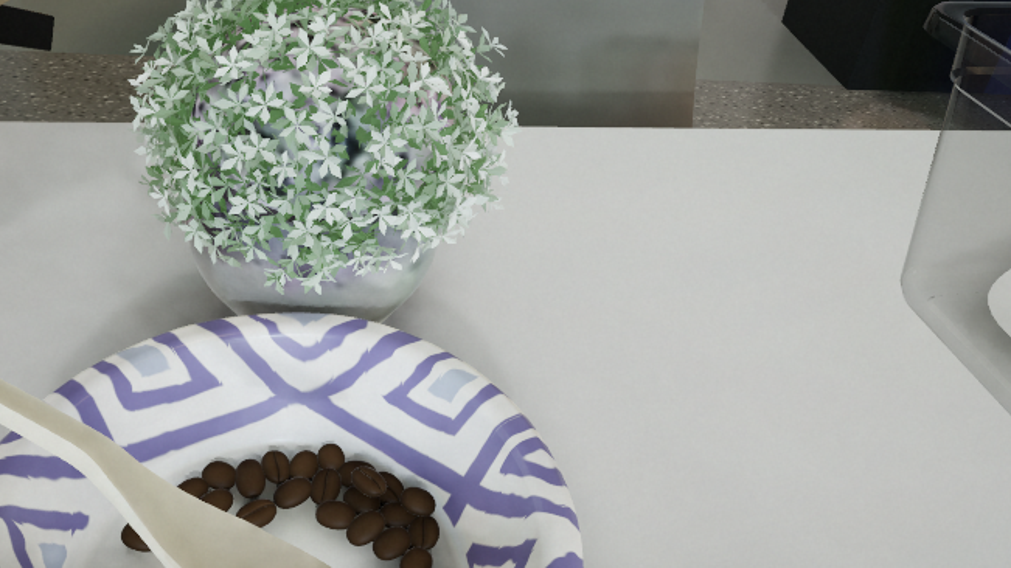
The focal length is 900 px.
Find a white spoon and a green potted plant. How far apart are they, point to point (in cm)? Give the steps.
White spoon: at (162, 503), depth: about 17.2 cm
Green potted plant: at (340, 123), depth: about 24.9 cm
Offset across the image: about 8.2 cm
Depth offset = 24.9 - 17.2 = 7.7 cm
Total distance = sqrt(offset across the image^2 + depth offset^2) = sqrt(8.2^2 + 7.7^2) = 11.2 cm
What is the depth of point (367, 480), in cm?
25.7
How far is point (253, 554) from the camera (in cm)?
18.0
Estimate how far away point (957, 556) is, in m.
0.27
